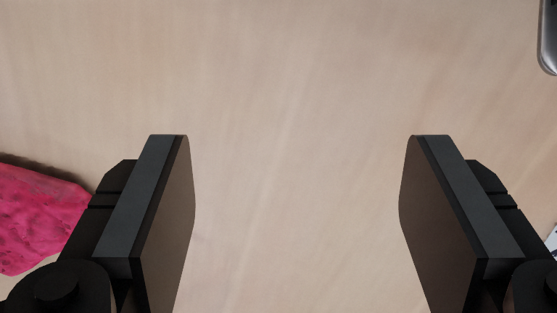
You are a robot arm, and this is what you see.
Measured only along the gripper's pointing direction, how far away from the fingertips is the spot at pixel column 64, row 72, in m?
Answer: 0.224 m
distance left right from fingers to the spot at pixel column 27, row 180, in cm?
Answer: left: 18.9 cm
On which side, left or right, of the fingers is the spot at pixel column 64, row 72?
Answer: left
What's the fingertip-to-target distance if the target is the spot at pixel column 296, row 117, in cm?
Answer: 24.7 cm
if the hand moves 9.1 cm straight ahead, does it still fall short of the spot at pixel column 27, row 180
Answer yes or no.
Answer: yes
